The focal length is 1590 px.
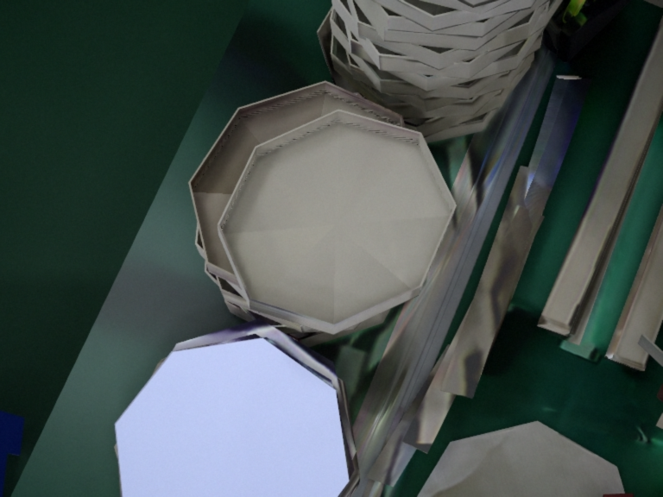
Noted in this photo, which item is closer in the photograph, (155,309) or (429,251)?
(429,251)

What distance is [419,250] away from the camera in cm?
240.8

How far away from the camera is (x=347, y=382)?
2.60m

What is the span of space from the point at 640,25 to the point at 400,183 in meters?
0.62

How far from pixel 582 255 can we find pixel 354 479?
1.730ft

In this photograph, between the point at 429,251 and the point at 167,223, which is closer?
the point at 429,251

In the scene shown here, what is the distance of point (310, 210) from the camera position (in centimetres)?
244.3

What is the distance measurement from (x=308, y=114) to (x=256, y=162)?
136 millimetres

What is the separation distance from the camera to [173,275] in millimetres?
2684

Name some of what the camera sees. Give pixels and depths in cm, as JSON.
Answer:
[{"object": "tray", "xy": [297, 218], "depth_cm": 244.0}]

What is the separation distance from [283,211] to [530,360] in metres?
0.49

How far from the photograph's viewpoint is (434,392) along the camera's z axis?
254.1 centimetres

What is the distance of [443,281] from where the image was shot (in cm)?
264.7

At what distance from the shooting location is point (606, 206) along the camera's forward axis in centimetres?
263.1

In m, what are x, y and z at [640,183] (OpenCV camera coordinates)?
(0.521, -0.110, 2.684)

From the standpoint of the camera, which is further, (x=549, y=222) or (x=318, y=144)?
(x=549, y=222)

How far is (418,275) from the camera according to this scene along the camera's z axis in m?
2.39

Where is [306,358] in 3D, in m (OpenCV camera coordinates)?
(-0.040, 0.174, 2.512)
